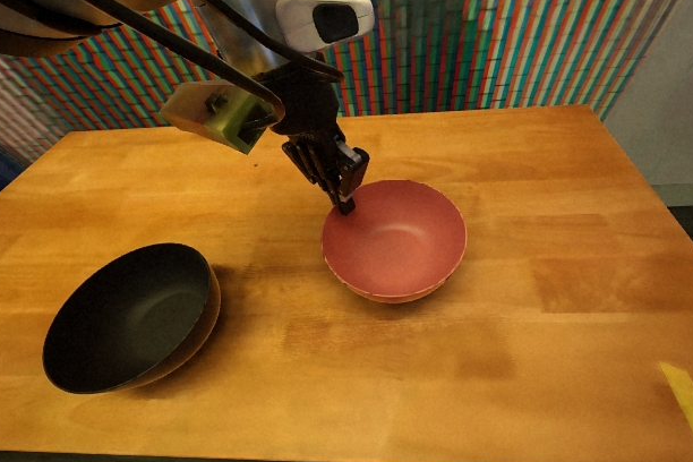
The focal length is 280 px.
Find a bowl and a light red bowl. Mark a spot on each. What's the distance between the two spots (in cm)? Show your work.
Bowl: pixel (126, 335), depth ≈ 34.8 cm
Light red bowl: pixel (395, 264), depth ≈ 36.5 cm
Gap across the image ≈ 35.3 cm
Depth gap = 36.5 - 34.8 = 1.7 cm
Distance = √(gap across the image² + depth gap²) = √(35.3² + 1.7²) = 35.3 cm
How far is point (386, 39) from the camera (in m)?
0.695
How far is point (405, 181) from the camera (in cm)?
36.9
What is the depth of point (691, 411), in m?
0.269
